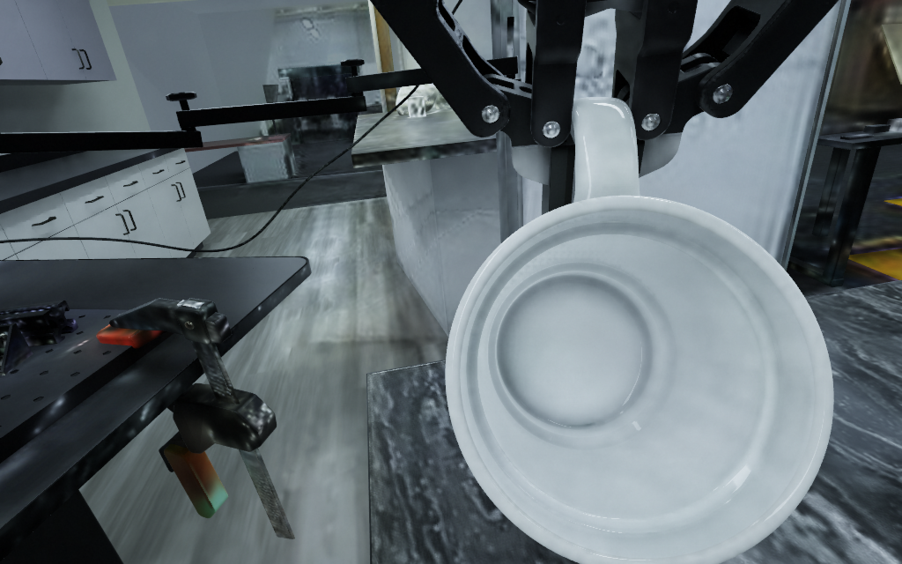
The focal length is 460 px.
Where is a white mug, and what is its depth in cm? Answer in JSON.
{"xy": [677, 408], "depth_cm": 16.3}
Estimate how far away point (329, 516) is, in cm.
135.5
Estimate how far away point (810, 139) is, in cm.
134.5
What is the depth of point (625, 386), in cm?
19.9
